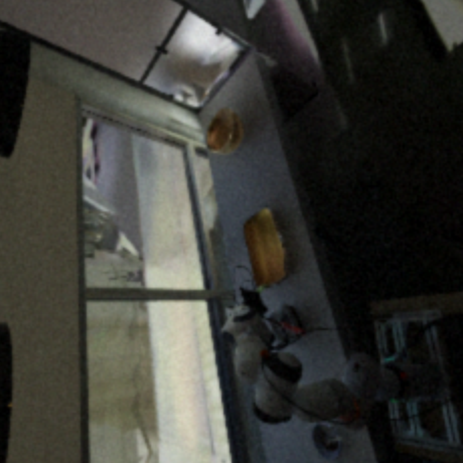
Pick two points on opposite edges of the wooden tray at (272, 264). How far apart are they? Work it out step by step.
Actual size ≈ 44.7 cm
Edge pixels: (257, 211), (274, 285)
Apparent size = sqrt((274 - 257)^2 + (285 - 211)^2) = 76 px
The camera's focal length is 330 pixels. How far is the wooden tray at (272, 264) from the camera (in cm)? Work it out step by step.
Distance from the camera = focal length * actual size / apparent size = 330 * 44.7 / 76 = 194.1 cm
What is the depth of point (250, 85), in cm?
221.3
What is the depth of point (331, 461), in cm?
149.3
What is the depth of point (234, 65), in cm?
231.0
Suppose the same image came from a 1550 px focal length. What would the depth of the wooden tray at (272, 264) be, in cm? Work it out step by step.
Distance from the camera = focal length * actual size / apparent size = 1550 * 44.7 / 76 = 911.6 cm
